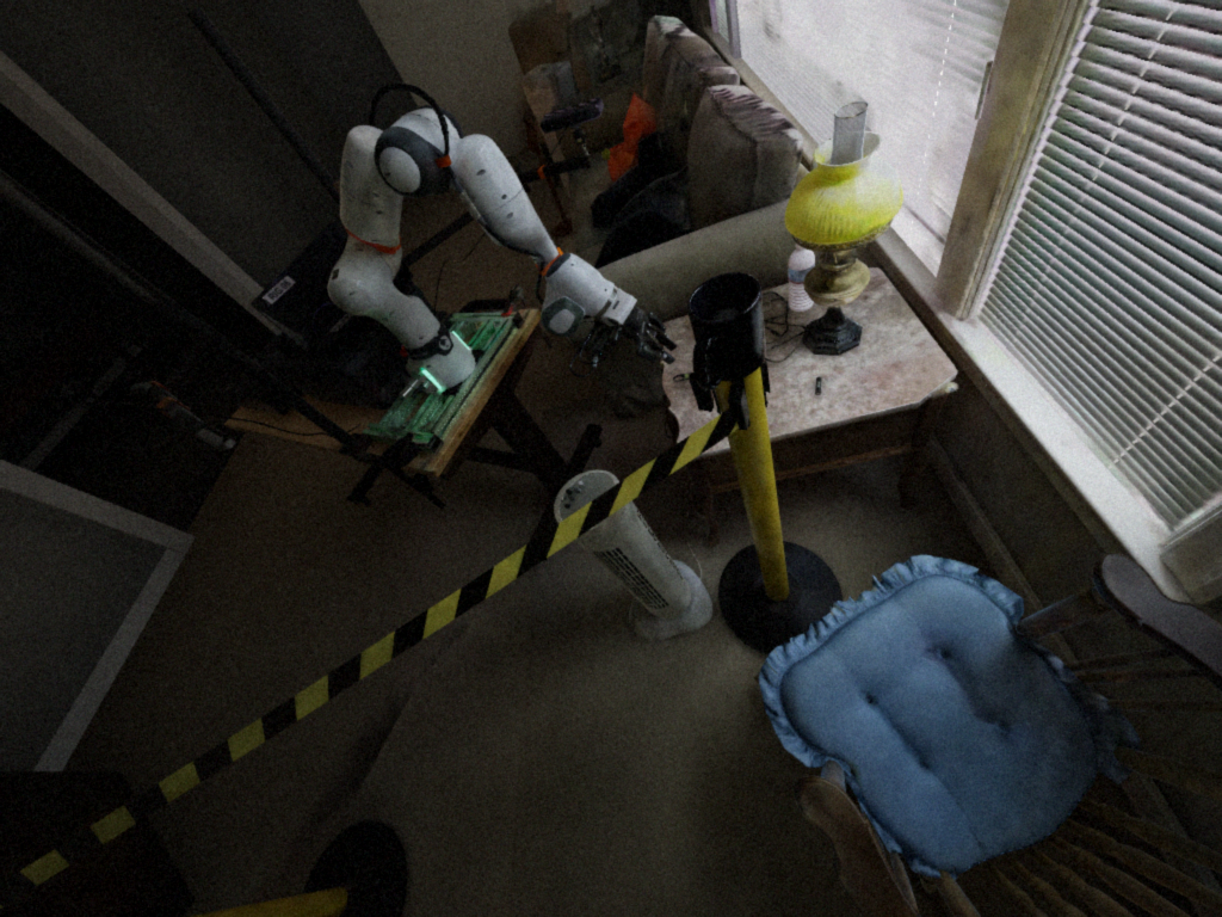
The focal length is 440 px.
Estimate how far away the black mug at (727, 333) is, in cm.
51.5
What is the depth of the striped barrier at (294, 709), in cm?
57.2
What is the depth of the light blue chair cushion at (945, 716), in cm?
74.2
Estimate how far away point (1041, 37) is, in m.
0.692
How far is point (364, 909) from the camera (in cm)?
120.3
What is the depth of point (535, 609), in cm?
159.7
